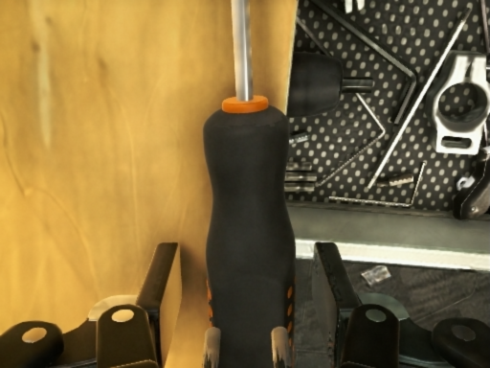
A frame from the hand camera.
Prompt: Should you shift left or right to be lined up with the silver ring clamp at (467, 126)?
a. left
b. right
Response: b

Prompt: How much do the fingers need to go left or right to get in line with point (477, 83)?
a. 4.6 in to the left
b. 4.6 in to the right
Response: b

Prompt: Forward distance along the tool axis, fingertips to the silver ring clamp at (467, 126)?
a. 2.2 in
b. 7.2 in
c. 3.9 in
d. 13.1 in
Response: c

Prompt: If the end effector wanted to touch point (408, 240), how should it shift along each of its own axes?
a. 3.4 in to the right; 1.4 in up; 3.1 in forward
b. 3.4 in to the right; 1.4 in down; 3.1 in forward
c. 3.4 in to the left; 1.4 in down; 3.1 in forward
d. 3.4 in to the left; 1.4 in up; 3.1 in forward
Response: b

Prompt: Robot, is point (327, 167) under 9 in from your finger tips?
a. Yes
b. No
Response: a

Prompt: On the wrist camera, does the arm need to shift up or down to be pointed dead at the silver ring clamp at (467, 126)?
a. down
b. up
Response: b

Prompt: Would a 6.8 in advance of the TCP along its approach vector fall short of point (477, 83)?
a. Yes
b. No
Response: b

